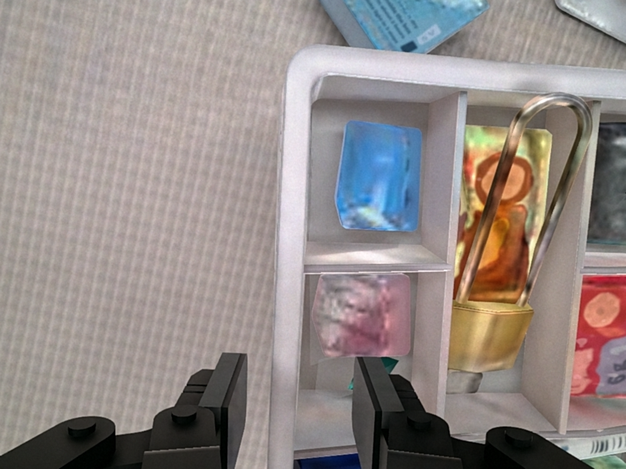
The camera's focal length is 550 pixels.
Prompt: Along the gripper's pointing direction, how far is the fingertip plane from the surface at (51, 281)? Round it. Answer in a sentence.
Response: In the gripper's forward direction, the gap from the tips to the surface at (51, 281) measures 25 cm.

Prompt: Forward gap along the approach axis between gripper tips and the surface at (574, 43)? Round it. Answer in a sentence.
Response: To be level with the surface at (574, 43), the gripper must still advance 26 cm.

Prompt: What advance is still needed to bring the fingertips level with the brass padlock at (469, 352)? Round it. Answer in a sentence.
Response: The gripper's remaining advance to be level with the brass padlock is 5 cm.

Prompt: the move, not forward, that aims the claw at the surface at (574, 43)? Round it. Answer in a sentence.
Response: The sideways and vertical offset from the gripper's axis to the surface at (574, 43) is 19 cm right and 14 cm up.

Prompt: How far are you from the surface at (299, 385)? Measure from the fingertips. Round it. Answer in a sentence.
Response: From the end effector fingertips to the surface at (299, 385) it is 7 cm.

Prompt: Measure the sideways offset of the brass padlock from the jaws. Round it. Answer in a sentence.
Response: The lateral shift required before the jaws line up with the brass padlock is 6 cm right.

Prompt: To get my fingers lined up with the surface at (51, 281), which way and how far do I move sideways? Round it. Answer in a sentence.
Response: The lateral move that lines the hand up with the surface at (51, 281) is 18 cm left.

